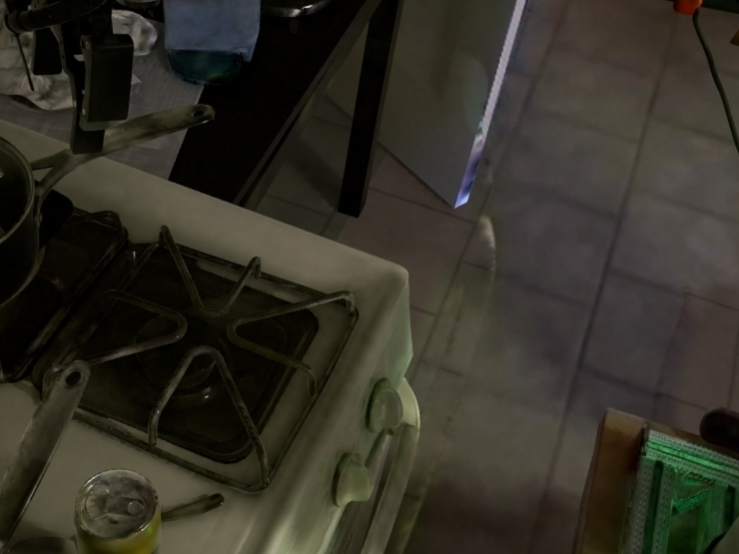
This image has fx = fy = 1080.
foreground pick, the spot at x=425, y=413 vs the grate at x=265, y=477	The grate at x=265, y=477
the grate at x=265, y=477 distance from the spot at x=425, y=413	123 cm
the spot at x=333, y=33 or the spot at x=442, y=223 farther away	The spot at x=442, y=223
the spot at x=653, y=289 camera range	239 cm
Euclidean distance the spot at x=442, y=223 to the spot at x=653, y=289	49 cm
